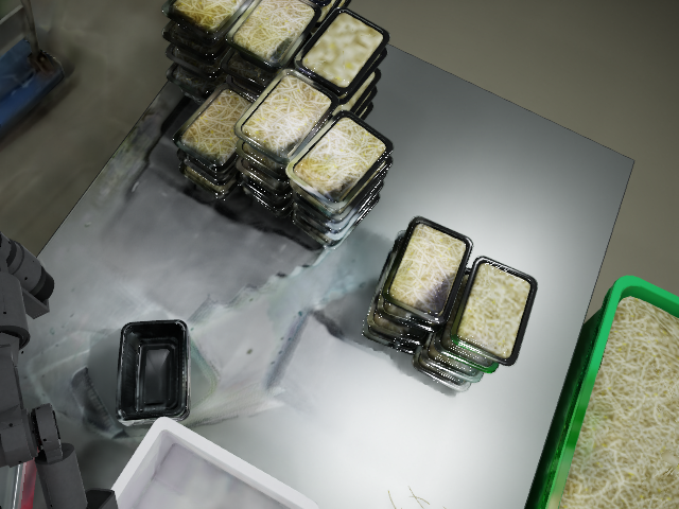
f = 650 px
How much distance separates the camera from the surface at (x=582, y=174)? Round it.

1.6 m

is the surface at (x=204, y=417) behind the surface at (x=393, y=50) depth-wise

No

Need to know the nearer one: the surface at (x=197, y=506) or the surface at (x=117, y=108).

The surface at (x=197, y=506)

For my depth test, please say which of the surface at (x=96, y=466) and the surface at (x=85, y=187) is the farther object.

The surface at (x=85, y=187)

